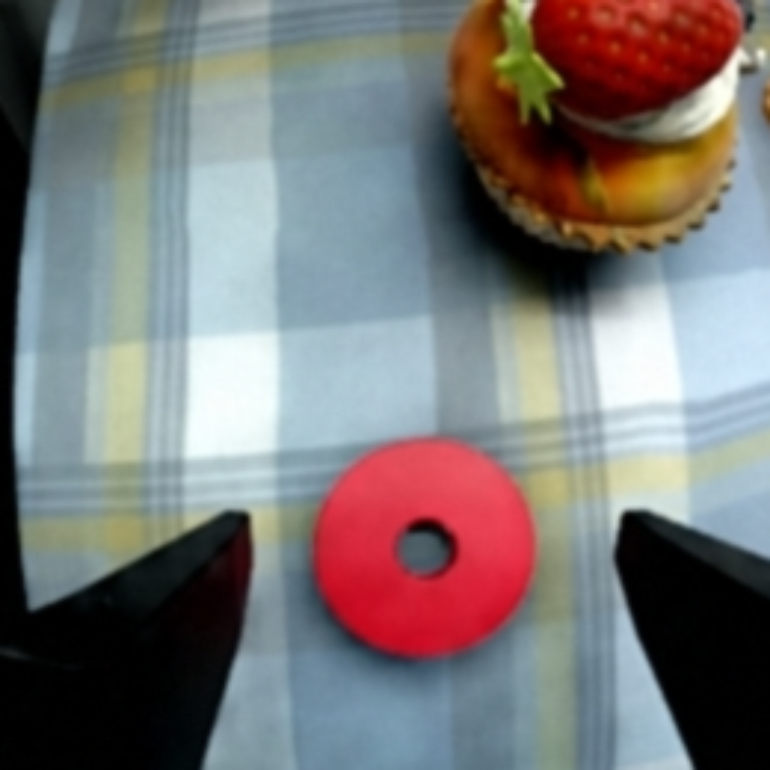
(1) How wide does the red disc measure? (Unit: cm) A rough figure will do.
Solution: 4 centimeters
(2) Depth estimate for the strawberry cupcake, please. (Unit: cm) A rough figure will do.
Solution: 9 centimeters
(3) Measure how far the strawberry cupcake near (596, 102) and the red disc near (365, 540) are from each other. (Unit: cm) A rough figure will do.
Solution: 9 centimeters
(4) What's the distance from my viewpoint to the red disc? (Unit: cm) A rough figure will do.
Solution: 13 centimeters
